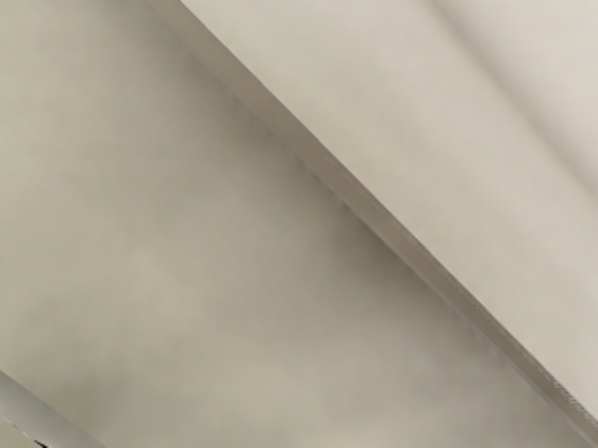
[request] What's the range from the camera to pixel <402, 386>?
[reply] 169 mm.
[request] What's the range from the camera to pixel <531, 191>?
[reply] 137 mm.
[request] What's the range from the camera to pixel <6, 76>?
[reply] 140 mm.
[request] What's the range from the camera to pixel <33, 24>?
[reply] 138 mm.
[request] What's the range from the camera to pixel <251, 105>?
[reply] 103 mm.
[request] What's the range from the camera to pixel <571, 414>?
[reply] 125 mm.
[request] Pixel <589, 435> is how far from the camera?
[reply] 126 mm.
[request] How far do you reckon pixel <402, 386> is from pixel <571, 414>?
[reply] 46 mm.
